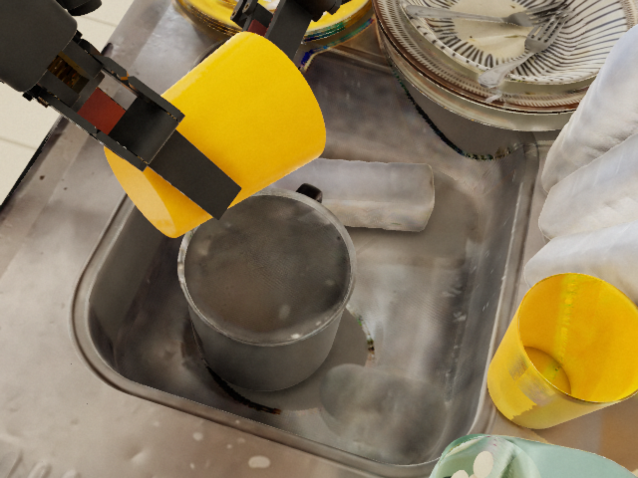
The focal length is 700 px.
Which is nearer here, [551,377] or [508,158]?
[551,377]

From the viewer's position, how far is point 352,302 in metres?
0.711

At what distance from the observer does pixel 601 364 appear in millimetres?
513

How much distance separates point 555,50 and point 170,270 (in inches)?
17.48

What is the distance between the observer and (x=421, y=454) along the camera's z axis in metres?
0.629

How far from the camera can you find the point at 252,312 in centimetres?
55.6

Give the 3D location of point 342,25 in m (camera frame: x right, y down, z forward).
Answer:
(0.023, -0.213, 0.696)

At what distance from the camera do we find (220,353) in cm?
58.9

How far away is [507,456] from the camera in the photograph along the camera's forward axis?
1.338ft

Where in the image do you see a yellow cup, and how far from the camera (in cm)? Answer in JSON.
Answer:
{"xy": [579, 323], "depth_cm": 52.0}

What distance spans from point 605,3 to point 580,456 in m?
0.503

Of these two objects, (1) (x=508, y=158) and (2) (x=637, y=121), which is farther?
(1) (x=508, y=158)

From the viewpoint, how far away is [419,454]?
2.067 feet

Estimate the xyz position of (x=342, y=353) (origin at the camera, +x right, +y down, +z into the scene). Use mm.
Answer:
(23, 112, 682)

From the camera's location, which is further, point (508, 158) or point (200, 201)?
point (508, 158)

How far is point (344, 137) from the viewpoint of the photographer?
0.794 metres

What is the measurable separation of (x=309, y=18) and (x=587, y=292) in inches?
10.76

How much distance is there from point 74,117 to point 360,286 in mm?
449
